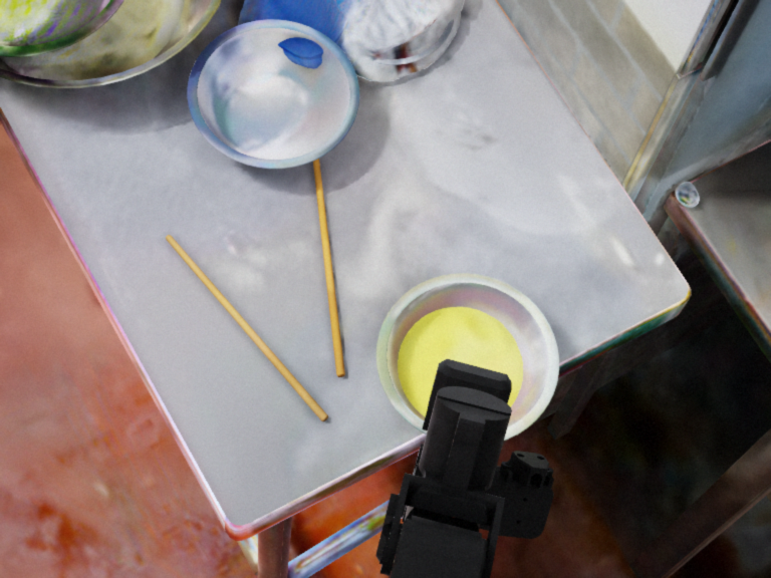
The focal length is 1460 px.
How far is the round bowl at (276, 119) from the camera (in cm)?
144.3
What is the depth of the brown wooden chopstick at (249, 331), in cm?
145.4
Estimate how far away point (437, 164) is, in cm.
148.8
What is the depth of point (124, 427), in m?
2.180
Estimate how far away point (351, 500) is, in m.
2.163
